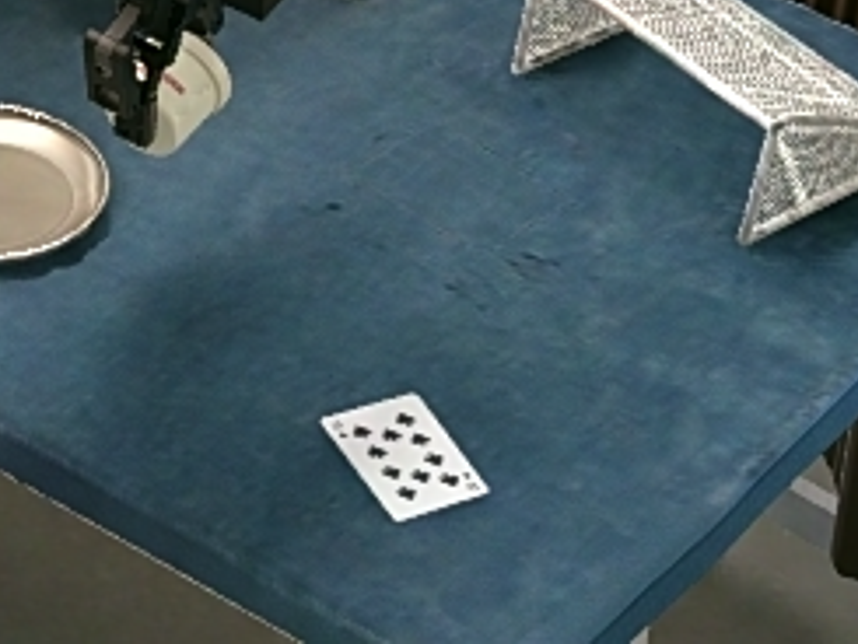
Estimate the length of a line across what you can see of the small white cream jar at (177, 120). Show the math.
Real size: about 5.0 cm
Edge pixels: (167, 153), (197, 63)
Size in pixels = sqrt((197 - 167)^2 + (153 - 63)^2) = 95 px
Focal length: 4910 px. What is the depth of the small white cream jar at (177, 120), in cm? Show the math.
Depth = focal length * real size / size in pixels = 4910 * 5.0 / 95 = 258.4 cm
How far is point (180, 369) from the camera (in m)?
2.593
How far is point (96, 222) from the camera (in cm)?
269.3
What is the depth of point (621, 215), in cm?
272.3
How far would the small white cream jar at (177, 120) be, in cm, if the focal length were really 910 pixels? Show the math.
Depth = focal length * real size / size in pixels = 910 * 5.0 / 95 = 47.9 cm
